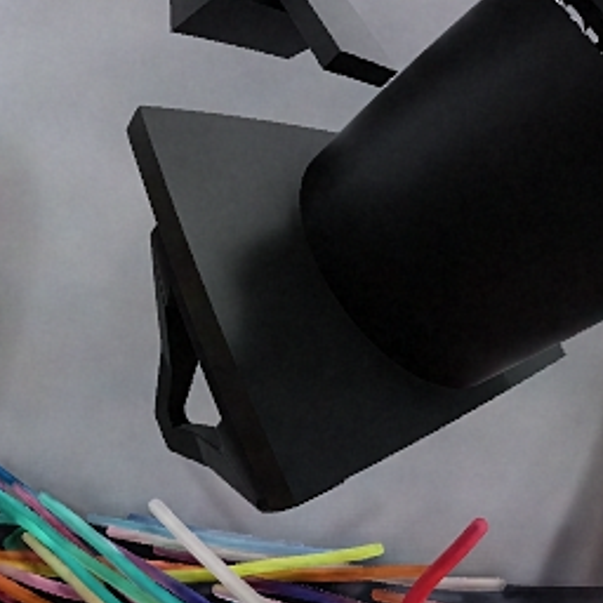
- What is the Euclidean distance between pixel (476, 154) and the long whitish rod at (217, 571) in inches?
= 7.0
- From where this photo was taken, how far away is the long whitish rod at (217, 571) in inches?
= 7.2
- How far away does pixel (476, 154) sit from the point where this was shot in inches?
= 2.5
- how far is it pixel (542, 175) to pixel (250, 366)
I need it in inches.
= 1.7
- At what distance from the camera does pixel (568, 288) appear in inches?
= 2.6
- Estimate the true distance between pixel (446, 41) and pixel (290, 387). I need it in inches.
= 2.2
